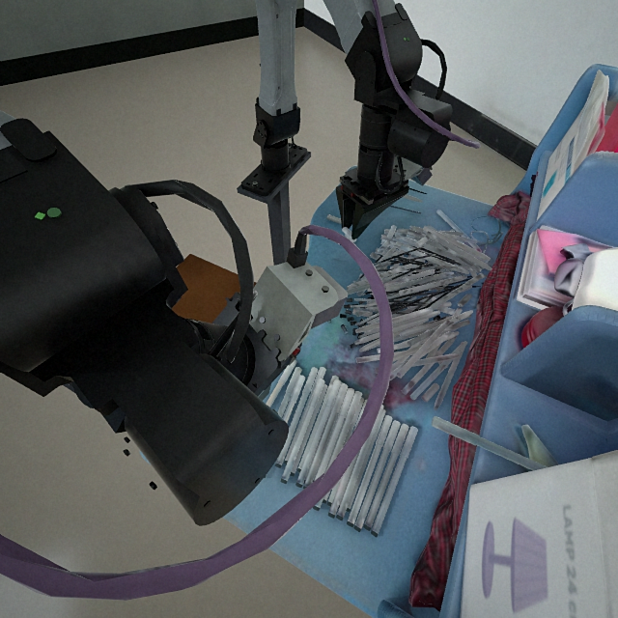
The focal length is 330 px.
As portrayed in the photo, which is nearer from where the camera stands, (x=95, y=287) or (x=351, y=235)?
(x=95, y=287)

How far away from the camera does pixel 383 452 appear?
0.43 m

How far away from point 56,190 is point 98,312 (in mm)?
49

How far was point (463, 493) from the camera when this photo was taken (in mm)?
351

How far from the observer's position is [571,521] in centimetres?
17.0

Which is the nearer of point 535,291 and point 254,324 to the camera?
point 254,324

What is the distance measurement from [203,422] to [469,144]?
1.454 ft

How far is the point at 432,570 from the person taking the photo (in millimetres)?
340

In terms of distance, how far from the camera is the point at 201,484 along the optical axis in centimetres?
12.4

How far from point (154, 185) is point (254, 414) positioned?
0.363 ft

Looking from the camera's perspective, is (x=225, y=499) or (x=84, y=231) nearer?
(x=84, y=231)

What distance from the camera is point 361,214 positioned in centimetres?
53.3

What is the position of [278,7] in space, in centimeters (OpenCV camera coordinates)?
(-4.6, -45.7, 49.5)

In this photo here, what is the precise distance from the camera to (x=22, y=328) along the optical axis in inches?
4.57

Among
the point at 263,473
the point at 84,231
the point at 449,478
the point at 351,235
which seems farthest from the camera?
the point at 351,235

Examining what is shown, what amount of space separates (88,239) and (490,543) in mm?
308

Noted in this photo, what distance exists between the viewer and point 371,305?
20.97 inches

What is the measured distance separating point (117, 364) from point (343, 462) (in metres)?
0.11

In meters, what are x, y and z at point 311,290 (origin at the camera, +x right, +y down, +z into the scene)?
(0.002, -0.014, 0.247)

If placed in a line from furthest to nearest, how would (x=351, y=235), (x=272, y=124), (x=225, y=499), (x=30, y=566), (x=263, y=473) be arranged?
(x=272, y=124)
(x=351, y=235)
(x=263, y=473)
(x=225, y=499)
(x=30, y=566)

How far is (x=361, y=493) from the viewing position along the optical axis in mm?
405

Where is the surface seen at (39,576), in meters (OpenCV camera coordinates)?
(-0.069, 0.069, 0.084)
